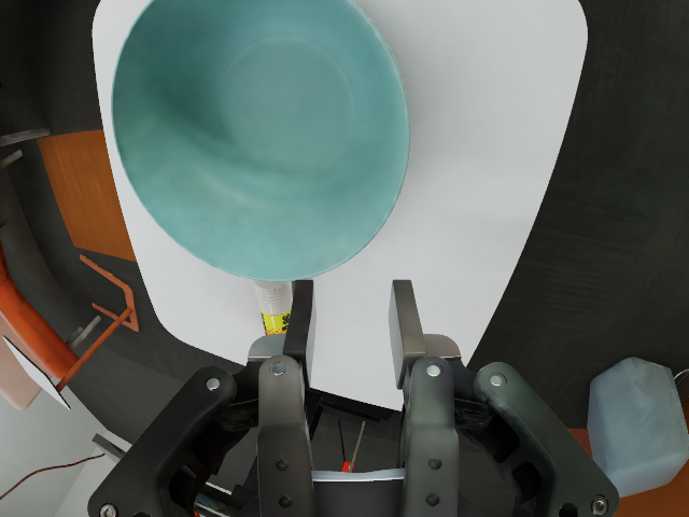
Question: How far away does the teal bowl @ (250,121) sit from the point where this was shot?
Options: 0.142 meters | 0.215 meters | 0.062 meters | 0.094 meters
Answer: 0.215 meters

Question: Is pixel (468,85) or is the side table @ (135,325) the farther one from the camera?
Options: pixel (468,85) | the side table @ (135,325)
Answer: the side table @ (135,325)

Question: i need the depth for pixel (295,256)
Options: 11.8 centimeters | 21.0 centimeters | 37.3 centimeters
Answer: 21.0 centimeters

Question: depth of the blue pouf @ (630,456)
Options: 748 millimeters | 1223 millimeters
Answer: 748 millimeters

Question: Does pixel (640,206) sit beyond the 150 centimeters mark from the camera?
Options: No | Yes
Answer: No

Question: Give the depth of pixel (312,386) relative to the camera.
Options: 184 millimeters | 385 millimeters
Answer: 385 millimeters

